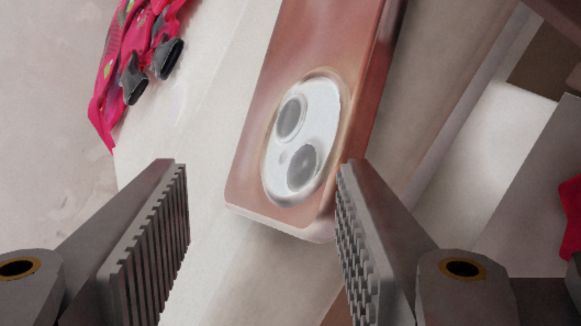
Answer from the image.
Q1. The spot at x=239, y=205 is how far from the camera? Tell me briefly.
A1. Roughly 198 mm from the viewpoint.

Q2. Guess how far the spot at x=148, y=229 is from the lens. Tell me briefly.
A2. Around 88 mm.

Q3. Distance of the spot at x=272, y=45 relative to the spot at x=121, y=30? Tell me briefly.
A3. I'd say 352 mm.

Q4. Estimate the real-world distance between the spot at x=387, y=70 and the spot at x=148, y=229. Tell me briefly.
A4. Best guess: 99 mm.

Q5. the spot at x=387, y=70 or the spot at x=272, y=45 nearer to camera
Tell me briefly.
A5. That would be the spot at x=387, y=70.

